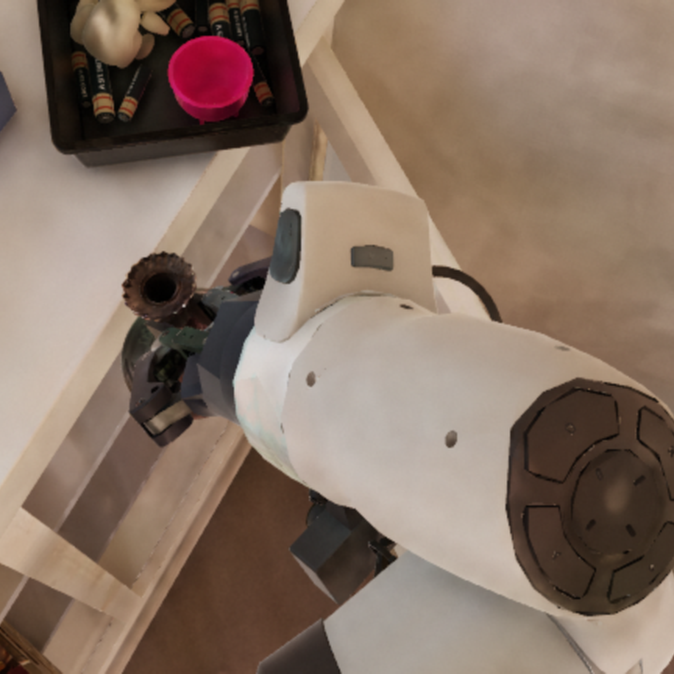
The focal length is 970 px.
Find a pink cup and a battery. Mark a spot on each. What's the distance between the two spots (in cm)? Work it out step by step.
Pink cup: pixel (197, 66), depth ≈ 70.0 cm
Battery: pixel (102, 88), depth ≈ 69.1 cm
Difference in the image plane ≈ 6.9 cm
Depth difference = 70.0 − 69.1 = 0.9 cm
Total distance = √(difference in the image plane² + depth difference²) = √(6.9² + 0.9²) = 7.0 cm
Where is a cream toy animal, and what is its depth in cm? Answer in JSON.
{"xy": [116, 42], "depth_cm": 66.8}
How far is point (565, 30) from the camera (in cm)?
78.0
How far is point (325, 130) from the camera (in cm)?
88.5
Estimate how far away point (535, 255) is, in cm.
110.0
